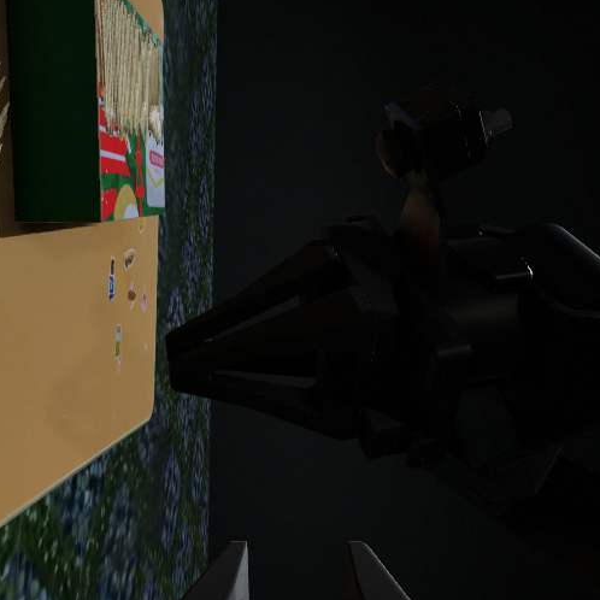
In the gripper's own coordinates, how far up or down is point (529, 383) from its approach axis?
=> 0.037 meters down
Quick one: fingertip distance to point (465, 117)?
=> 0.149 meters
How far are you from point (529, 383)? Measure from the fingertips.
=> 0.182 meters
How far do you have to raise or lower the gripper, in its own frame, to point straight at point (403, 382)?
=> 0.035 meters down
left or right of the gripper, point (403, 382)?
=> right
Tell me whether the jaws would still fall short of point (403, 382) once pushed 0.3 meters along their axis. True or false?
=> false
